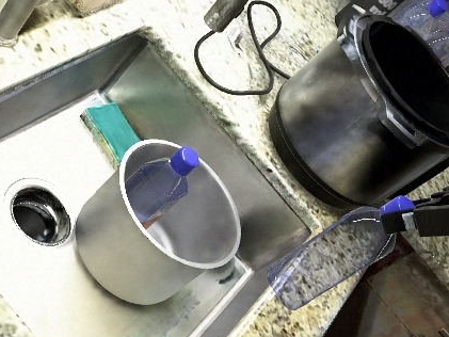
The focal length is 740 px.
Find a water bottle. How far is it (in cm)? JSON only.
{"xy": [349, 245], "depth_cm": 79.0}
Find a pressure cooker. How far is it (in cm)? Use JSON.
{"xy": [405, 111], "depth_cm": 98.1}
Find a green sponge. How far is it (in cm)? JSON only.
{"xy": [113, 143], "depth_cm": 112.6}
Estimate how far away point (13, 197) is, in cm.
100.4
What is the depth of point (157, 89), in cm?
114.4
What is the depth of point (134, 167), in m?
1.031
